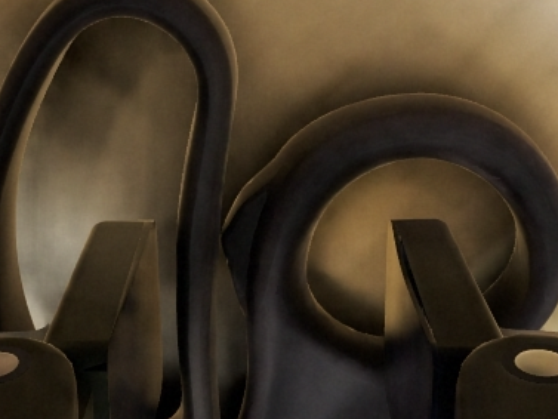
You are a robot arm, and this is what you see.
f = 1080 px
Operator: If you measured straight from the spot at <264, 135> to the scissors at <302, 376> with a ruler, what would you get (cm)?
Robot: 3.1
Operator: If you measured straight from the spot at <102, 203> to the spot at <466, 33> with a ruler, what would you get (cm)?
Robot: 5.1
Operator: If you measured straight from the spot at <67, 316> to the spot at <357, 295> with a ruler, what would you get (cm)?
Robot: 5.5
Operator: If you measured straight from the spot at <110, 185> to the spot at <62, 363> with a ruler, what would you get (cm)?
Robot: 5.7
